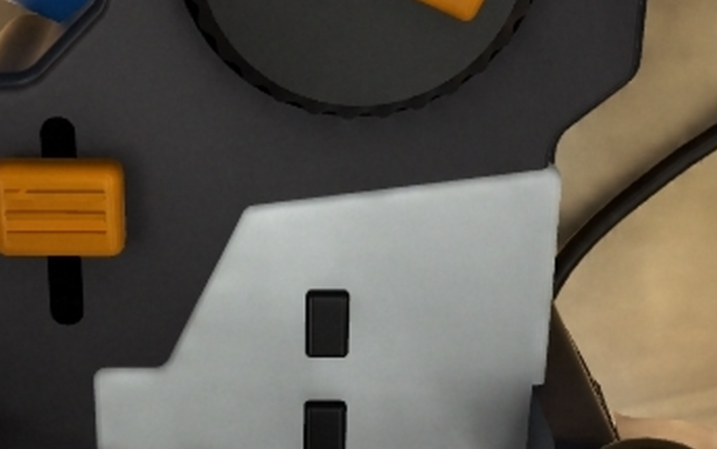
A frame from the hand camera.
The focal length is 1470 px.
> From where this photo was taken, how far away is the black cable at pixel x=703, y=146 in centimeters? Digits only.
18.2
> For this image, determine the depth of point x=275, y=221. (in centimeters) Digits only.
13.7
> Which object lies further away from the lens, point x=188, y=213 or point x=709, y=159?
point x=709, y=159
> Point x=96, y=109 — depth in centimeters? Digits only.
13.2
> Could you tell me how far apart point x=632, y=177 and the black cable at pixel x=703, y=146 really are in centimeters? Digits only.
1.0
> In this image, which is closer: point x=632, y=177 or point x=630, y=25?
point x=630, y=25
